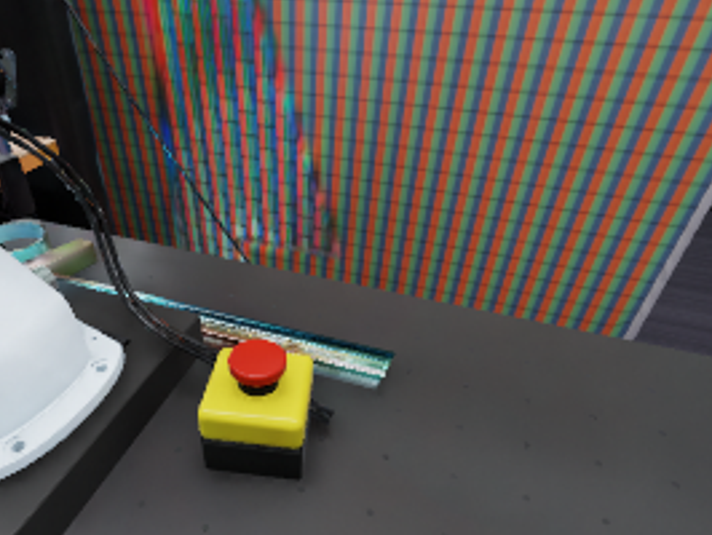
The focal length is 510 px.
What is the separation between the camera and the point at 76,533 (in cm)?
28.6

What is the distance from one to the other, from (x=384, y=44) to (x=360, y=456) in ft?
2.297

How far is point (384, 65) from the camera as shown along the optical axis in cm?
89.2

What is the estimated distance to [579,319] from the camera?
3.394 ft

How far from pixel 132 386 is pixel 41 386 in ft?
0.215

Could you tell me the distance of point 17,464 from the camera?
0.270 meters

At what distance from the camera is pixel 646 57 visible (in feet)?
2.678

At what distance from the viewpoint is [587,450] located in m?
0.402

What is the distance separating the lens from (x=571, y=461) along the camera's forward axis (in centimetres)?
39.1

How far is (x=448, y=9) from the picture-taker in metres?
0.837

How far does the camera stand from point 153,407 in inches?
14.77

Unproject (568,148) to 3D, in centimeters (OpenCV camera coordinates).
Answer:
(31.3, -16.7, 89.3)

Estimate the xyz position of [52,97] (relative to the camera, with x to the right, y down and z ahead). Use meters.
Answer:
(-0.532, -0.278, 0.846)

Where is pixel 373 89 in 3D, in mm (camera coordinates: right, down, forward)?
(9, -279, 913)

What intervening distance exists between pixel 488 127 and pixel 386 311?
485 millimetres
